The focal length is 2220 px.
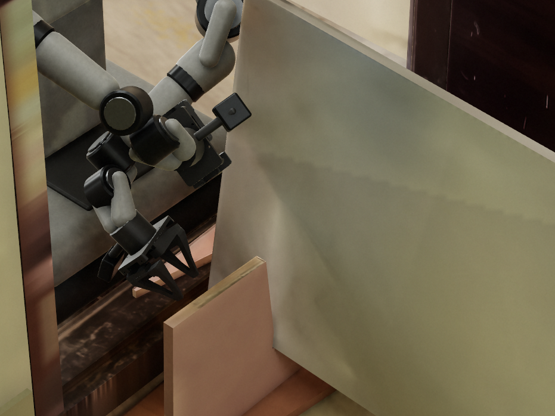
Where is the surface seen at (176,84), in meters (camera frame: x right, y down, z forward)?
(-0.157, -0.191, 3.459)

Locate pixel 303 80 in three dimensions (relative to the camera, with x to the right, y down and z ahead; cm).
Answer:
(3.8, -18.2, 318.4)

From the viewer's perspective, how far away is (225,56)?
11.371 ft

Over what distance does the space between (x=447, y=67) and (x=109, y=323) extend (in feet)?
2.595

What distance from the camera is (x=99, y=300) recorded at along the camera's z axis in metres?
3.641

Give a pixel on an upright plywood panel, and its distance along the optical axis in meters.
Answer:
[238,406], 3.484 meters

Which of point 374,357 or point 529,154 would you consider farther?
point 374,357

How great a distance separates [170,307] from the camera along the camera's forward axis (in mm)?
3602

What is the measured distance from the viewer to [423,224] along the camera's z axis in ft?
10.313

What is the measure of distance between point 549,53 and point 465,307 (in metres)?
0.687

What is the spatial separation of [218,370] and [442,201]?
49.8 centimetres

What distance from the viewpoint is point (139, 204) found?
11.999 feet

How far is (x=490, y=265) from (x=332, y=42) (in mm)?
382

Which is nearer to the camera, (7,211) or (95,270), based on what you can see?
(7,211)

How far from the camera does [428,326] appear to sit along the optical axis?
3.226 meters

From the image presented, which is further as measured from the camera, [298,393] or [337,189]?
[298,393]

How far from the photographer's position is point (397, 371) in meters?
3.311

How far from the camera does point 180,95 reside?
3457mm
